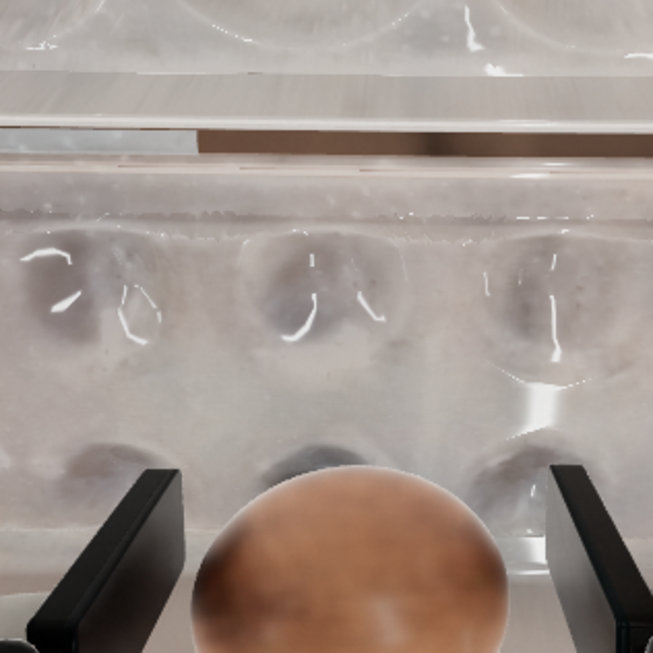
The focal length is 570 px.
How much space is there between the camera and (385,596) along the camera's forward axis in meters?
0.103

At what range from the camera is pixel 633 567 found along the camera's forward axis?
9.1 centimetres

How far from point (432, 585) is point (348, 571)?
0.046ft

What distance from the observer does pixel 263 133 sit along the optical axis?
0.110m

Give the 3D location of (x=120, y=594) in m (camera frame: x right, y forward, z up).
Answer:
(-0.029, 0.106, -0.037)

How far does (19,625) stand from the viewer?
9.8cm

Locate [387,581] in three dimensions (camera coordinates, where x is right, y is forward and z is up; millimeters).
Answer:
(12, 103, -38)

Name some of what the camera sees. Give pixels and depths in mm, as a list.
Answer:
- brown egg (399,561): 105 mm

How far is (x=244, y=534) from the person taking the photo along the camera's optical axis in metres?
0.117

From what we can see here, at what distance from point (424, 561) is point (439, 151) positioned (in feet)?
0.238

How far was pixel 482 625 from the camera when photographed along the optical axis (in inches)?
4.15

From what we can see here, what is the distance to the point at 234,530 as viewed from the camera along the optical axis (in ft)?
0.396

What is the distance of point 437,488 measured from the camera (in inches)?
4.67
